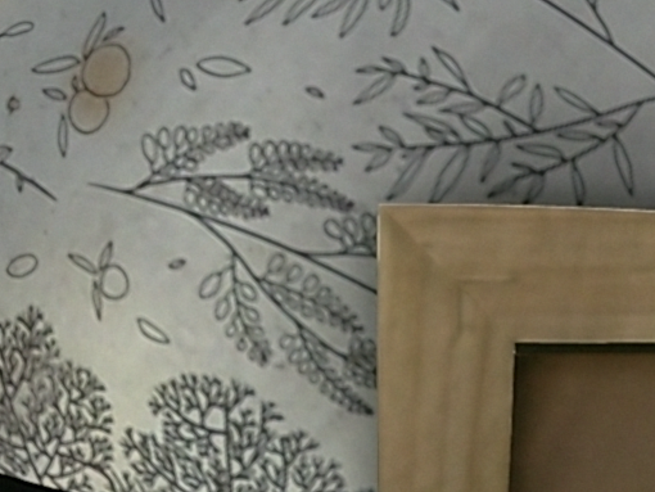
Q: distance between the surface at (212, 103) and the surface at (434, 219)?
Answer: 1.9 inches.
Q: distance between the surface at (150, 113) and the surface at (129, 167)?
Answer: 0.4 inches.
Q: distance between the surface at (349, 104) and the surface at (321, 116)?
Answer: 0.2 inches.
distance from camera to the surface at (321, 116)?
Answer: 3.9 inches.
